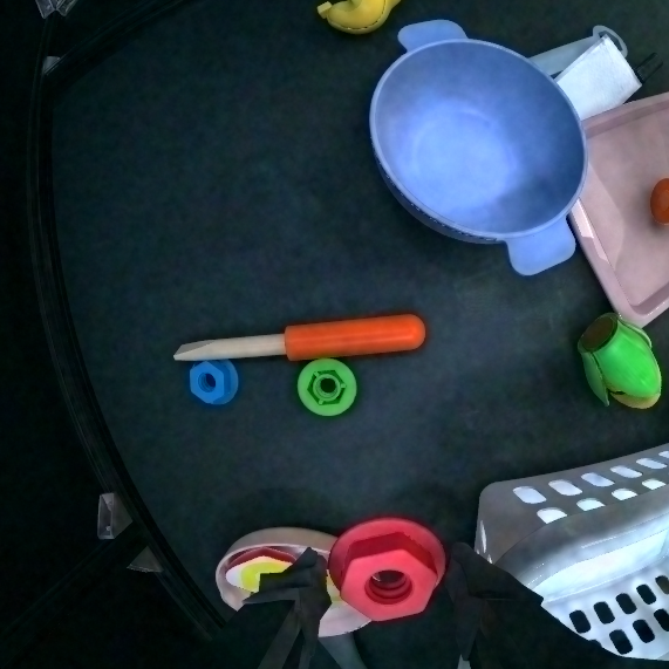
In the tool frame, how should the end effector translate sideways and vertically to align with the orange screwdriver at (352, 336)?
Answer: left by 1.6cm and up by 5.4cm
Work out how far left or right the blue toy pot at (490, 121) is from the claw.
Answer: right by 7.2cm
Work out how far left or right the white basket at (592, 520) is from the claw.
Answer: right by 8.6cm
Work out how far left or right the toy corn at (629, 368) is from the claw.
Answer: right by 14.5cm
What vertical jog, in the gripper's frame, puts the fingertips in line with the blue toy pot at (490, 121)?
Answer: up by 19.3cm
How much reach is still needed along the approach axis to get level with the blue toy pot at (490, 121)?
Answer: 12.6cm
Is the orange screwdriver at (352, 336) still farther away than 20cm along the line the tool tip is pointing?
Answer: no
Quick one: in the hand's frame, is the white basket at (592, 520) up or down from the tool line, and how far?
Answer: down by 1.7cm
